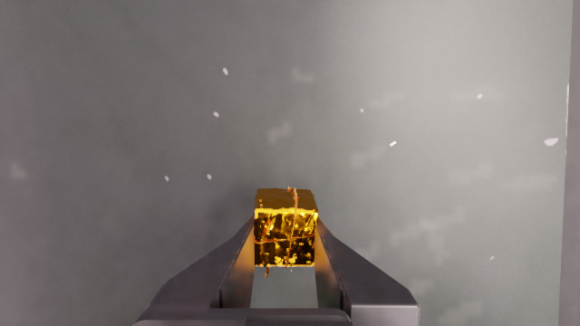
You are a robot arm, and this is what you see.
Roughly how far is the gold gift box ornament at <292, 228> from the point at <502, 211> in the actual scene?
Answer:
181mm
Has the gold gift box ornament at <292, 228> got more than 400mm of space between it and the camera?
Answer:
no
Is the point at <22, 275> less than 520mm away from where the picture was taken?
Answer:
yes
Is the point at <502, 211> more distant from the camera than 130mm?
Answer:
yes
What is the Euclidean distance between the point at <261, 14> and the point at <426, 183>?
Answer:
171mm
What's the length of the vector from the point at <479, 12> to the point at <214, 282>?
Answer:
235mm
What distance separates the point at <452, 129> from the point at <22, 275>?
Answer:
362mm
